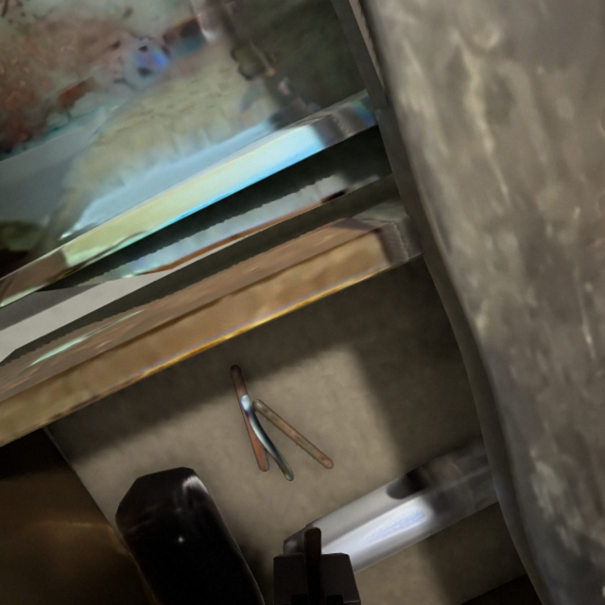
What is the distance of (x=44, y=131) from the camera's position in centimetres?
21.2

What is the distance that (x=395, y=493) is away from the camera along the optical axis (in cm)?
27.5

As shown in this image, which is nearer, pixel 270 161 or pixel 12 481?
pixel 270 161

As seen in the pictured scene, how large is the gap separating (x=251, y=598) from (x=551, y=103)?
229mm

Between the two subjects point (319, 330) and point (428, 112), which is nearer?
point (428, 112)

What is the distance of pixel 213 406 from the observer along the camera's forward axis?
266 mm

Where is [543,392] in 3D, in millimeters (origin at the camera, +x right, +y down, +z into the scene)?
(61, 23, 155)

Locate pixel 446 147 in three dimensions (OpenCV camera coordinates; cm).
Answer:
(3.2, -3.5, 13.7)

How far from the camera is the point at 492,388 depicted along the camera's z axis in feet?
0.508

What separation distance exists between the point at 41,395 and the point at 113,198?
0.219 ft

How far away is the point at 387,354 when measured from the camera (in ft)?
0.874

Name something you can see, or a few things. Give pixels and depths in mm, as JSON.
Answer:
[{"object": "small rod", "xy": [285, 464], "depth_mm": 272}, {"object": "black case", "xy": [185, 517], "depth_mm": 253}]

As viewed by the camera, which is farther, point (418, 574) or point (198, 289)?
point (418, 574)

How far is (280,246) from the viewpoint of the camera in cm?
19.7

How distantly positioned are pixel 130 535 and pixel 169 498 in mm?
26

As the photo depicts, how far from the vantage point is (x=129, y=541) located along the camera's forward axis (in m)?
0.262

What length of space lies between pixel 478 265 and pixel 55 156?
0.471ft

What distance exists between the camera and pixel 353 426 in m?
0.275
